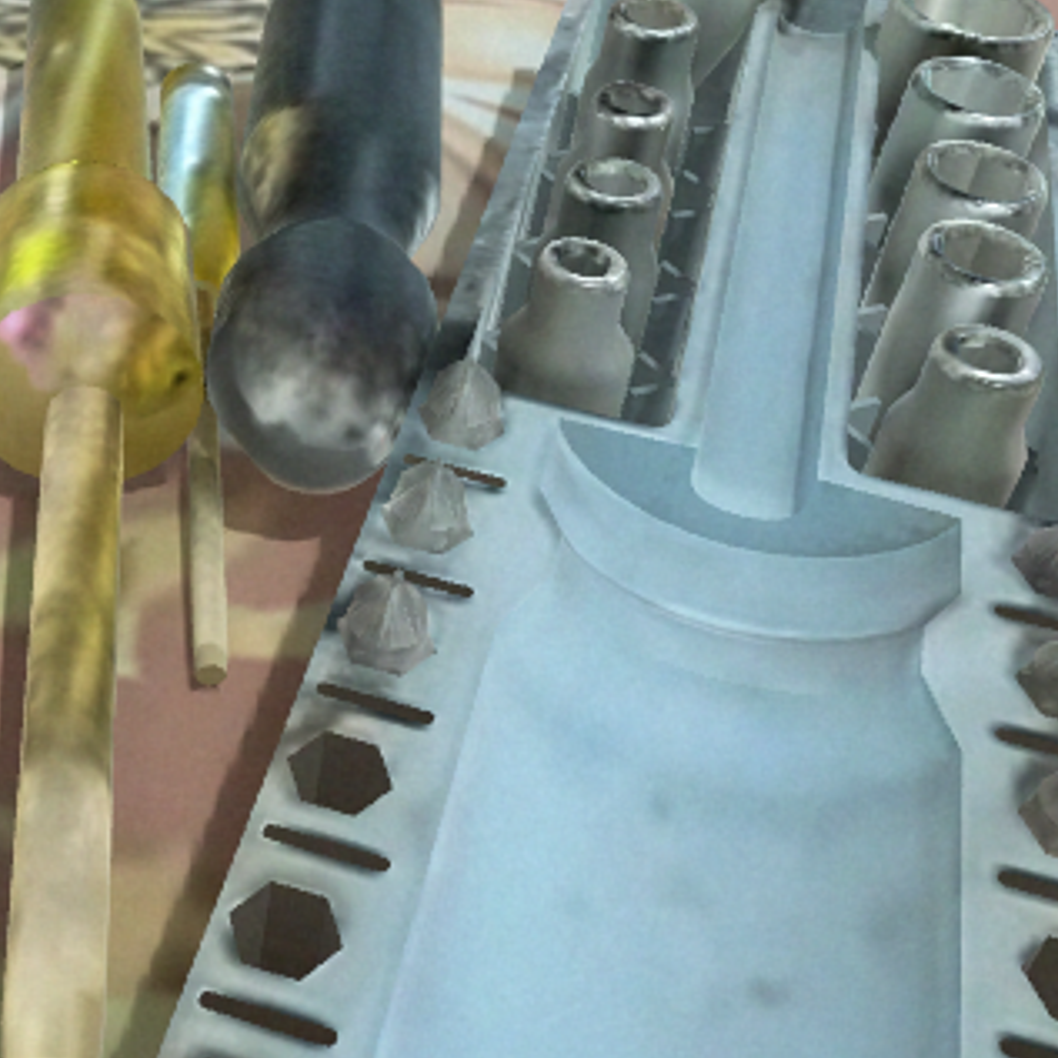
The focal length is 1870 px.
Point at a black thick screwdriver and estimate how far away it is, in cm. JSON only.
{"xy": [352, 375], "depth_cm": 16.5}
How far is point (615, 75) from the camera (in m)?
0.200
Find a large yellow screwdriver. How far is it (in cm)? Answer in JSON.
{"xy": [55, 372], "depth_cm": 16.5}
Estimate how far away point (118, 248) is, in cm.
17.1
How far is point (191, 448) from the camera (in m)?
0.177
